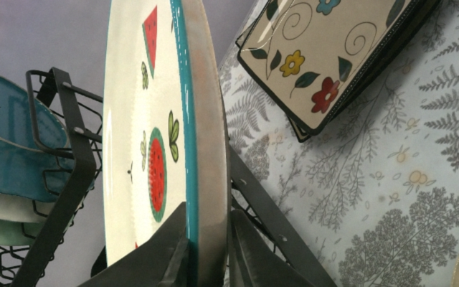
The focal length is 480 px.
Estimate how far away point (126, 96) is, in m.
0.273
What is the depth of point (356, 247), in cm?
44.1
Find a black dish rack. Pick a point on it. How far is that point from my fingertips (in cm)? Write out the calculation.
Where the fingertips would meet: pixel (211, 197), depth ≈ 14.2 cm
Black dish rack: pixel (81, 144), depth ≈ 38.8 cm
Forward = object depth - fingertip depth = 38.8 - 14.2 = 24.6 cm
Right of the fingertips ≈ -11.6 cm
Down from the fingertips ≈ -1.5 cm
Distance = √(forward² + right² + down²) = √(24.6² + (-11.6)² + (-1.5)²) = 27.2 cm
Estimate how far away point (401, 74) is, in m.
0.460
